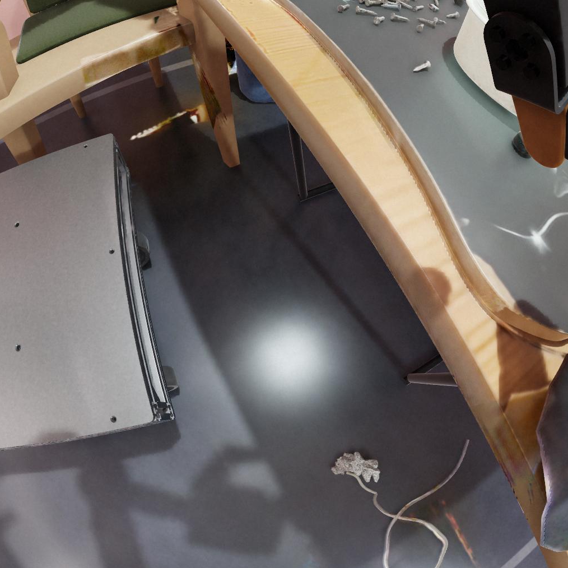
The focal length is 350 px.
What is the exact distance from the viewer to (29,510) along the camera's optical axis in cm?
66.3

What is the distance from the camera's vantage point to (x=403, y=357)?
2.935ft

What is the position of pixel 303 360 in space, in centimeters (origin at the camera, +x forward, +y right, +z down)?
(87.8, 4.8, 19.3)

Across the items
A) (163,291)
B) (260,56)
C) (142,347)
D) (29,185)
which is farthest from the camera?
(163,291)

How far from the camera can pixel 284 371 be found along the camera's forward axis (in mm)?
865

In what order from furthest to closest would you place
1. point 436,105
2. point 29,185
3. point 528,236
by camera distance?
point 29,185 > point 436,105 > point 528,236

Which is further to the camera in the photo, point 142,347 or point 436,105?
point 142,347

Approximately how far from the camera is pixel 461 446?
81.5 cm

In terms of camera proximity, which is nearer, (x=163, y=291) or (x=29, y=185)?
(x=29, y=185)

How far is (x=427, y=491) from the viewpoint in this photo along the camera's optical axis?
0.771 metres

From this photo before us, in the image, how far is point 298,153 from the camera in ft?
2.623

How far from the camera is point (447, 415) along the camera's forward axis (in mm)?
845

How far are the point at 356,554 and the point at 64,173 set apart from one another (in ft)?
3.548

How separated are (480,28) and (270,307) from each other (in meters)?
0.800

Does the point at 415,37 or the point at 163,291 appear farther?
the point at 163,291

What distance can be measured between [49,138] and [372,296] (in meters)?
1.294

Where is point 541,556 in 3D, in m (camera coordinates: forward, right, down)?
(0.678, 0.797, 0.899)

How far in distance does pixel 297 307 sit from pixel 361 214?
0.743 m

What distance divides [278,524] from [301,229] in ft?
2.601

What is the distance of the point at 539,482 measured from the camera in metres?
0.129

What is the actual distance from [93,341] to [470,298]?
1.605ft

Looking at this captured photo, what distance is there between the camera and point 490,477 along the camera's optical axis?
2.568 feet

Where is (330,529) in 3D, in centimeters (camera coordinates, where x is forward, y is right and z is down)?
(73.0, 10.5, 61.2)
